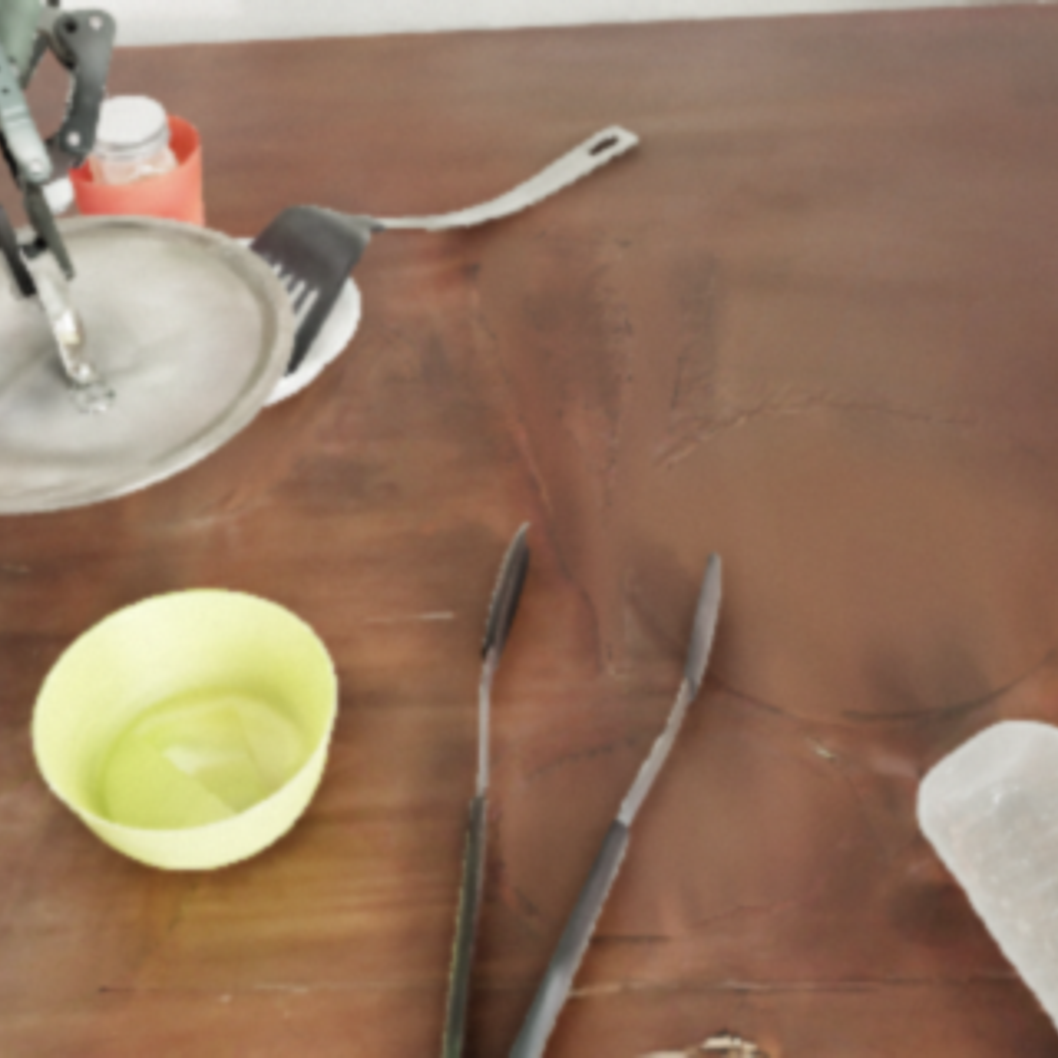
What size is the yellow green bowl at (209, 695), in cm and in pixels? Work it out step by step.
Physical size: about 11.7 cm
Edge pixels: (33, 730), (329, 730)
Size in pixels = 329 - 33 = 296 px
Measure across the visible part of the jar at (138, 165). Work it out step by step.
Physical size: about 4.6 cm
Edge pixels: (92, 170), (178, 162)
Size in pixels = sqrt((178 - 92)^2 + (170 - 162)^2) = 86 px
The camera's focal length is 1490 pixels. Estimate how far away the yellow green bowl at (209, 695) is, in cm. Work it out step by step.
Depth = focal length * physical size / size in pixels = 1490 * 11.7 / 296 = 58.9 cm
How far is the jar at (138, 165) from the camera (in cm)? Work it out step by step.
Depth = focal length * physical size / size in pixels = 1490 * 4.6 / 86 = 79.7 cm
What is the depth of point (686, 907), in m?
0.559
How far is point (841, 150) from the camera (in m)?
0.918
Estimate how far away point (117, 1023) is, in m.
0.542
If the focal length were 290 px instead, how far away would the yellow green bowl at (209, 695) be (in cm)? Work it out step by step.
Depth = focal length * physical size / size in pixels = 290 * 11.7 / 296 = 11.5 cm
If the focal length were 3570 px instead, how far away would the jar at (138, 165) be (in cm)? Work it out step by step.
Depth = focal length * physical size / size in pixels = 3570 * 4.6 / 86 = 191.0 cm
